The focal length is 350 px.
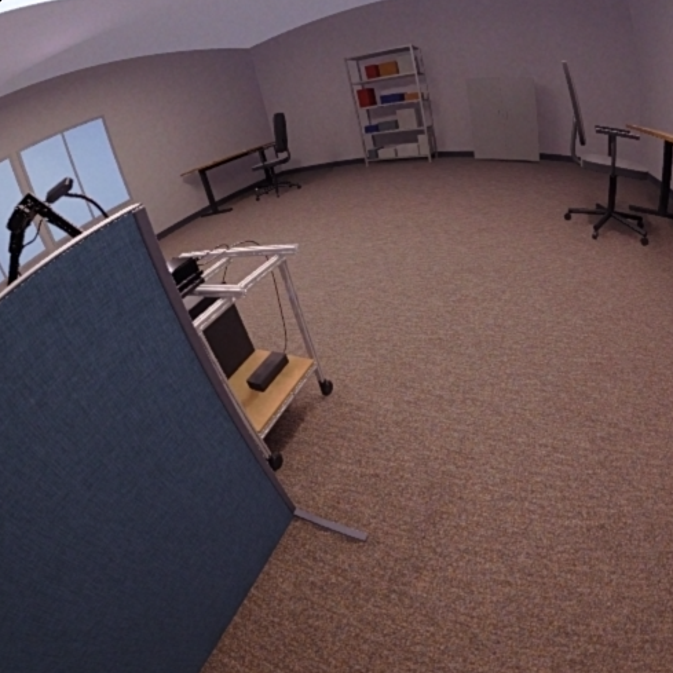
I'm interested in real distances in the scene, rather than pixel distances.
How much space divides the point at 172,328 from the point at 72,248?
178mm

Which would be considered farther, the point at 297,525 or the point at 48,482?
the point at 297,525

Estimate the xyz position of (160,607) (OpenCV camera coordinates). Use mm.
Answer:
(-312, 454, 411)

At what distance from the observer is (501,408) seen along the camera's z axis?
0.92 m

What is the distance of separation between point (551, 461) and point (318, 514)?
24.42 inches

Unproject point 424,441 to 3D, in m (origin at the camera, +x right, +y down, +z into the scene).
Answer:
(0.242, 0.287, 0.904)

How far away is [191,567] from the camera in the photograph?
1.595 feet

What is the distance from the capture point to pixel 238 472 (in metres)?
0.59

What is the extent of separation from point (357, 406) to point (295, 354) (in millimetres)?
405

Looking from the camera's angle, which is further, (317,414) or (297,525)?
(317,414)

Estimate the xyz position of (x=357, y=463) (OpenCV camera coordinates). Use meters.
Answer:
(0.054, 0.343, 0.899)

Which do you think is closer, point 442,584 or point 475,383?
point 442,584

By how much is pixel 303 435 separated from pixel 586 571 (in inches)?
33.88

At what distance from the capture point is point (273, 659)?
50.1 centimetres

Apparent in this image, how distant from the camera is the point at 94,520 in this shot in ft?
1.07

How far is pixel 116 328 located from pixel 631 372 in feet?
4.45

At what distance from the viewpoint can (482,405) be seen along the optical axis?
951 mm

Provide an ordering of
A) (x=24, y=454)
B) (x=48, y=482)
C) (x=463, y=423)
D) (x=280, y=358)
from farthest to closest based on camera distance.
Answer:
(x=280, y=358)
(x=463, y=423)
(x=48, y=482)
(x=24, y=454)

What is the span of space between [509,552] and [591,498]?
10.03 inches

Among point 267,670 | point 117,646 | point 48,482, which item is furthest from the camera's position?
point 267,670

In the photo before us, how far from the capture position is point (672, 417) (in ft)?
2.24

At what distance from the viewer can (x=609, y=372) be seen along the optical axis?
0.90 metres

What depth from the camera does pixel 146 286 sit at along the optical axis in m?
0.39
